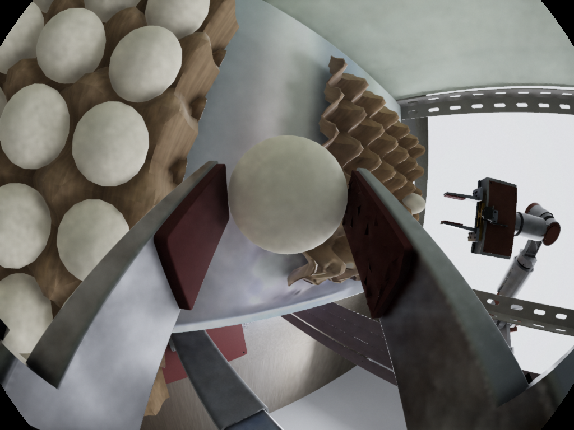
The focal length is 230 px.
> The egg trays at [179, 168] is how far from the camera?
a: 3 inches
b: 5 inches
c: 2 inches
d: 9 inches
b
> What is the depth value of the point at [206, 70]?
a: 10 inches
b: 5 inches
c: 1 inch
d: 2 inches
b
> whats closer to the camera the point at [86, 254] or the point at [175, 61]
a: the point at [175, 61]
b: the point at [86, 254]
b
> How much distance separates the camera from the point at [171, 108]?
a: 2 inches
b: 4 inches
b
